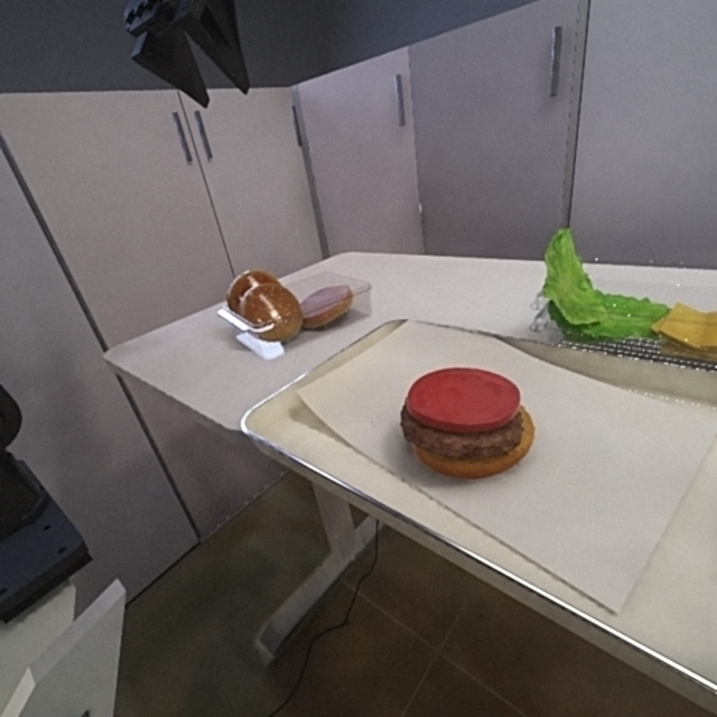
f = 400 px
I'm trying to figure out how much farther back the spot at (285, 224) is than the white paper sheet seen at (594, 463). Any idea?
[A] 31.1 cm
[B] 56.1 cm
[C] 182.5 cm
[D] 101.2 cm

[D] 101.2 cm

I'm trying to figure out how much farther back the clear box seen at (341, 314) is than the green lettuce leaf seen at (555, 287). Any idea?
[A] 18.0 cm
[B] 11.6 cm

[A] 18.0 cm

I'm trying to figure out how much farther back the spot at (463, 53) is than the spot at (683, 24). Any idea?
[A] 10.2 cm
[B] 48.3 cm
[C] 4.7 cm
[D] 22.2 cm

[D] 22.2 cm

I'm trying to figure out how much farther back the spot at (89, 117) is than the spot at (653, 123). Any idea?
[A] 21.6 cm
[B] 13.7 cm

[B] 13.7 cm

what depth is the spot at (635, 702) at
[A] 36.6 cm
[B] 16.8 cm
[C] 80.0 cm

[C] 80.0 cm

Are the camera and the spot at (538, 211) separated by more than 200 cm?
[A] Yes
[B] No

[B] No

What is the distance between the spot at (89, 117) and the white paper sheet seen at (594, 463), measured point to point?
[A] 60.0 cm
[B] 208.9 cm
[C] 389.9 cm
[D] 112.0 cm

[D] 112.0 cm

